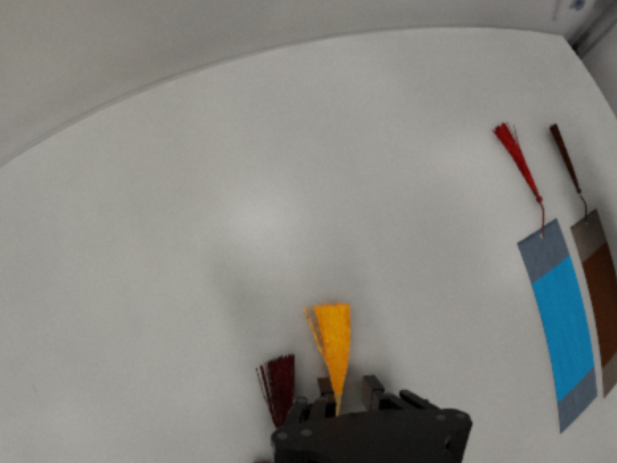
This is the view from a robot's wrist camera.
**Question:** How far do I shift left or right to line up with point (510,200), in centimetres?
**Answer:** Right by 17.1 cm

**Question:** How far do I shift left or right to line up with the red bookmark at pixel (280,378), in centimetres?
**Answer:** Left by 3.9 cm

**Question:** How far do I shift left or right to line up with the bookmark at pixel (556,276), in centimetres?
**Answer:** Right by 22.4 cm

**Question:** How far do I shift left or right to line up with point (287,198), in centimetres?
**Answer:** Left by 3.5 cm

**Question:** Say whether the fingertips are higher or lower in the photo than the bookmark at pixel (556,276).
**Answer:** Lower

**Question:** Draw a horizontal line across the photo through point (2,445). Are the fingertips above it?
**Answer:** Yes

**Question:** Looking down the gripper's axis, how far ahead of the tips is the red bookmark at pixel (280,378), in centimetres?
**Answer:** 2.8 cm

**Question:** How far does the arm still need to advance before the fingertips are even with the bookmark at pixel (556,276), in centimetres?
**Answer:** 4.5 cm

